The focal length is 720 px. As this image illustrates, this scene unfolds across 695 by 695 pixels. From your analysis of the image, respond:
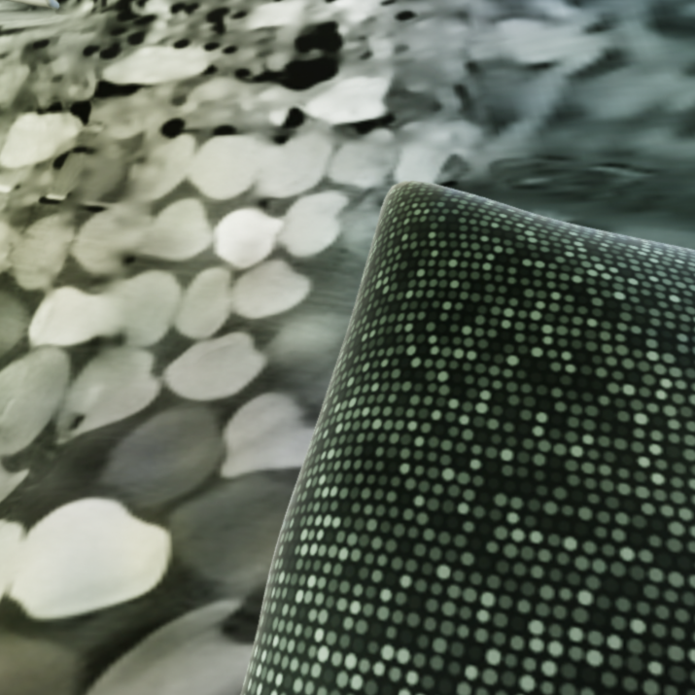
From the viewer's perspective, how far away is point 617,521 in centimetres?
23.1

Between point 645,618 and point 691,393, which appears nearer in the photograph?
point 645,618

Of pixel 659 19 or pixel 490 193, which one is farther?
pixel 659 19

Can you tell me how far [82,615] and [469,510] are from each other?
0.177 m

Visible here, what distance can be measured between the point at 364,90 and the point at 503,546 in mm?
339

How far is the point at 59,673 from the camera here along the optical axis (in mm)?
299

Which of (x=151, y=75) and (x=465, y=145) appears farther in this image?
(x=151, y=75)

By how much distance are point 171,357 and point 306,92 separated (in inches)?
7.94

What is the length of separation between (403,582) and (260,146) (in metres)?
0.302

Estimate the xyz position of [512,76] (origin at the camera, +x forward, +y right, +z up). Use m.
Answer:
(0.483, 0.111, 0.182)

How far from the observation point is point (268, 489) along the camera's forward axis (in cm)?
34.9

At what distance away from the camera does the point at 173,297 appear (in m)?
0.409

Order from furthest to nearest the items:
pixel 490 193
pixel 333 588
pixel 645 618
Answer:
pixel 490 193, pixel 333 588, pixel 645 618

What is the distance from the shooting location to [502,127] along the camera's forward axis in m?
0.460

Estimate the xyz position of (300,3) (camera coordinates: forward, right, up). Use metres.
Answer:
(0.516, -0.033, 0.246)

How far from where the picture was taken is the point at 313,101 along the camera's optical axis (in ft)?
1.545

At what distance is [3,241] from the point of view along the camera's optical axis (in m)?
0.419

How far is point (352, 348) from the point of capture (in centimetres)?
32.1

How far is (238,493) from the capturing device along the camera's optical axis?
34.4cm

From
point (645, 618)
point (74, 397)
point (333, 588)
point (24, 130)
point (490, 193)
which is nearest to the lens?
point (645, 618)

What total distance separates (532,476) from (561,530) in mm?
21

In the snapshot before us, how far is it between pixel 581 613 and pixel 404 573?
56mm

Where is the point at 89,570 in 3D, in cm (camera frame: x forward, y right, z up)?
(32.3, -11.5, -9.9)
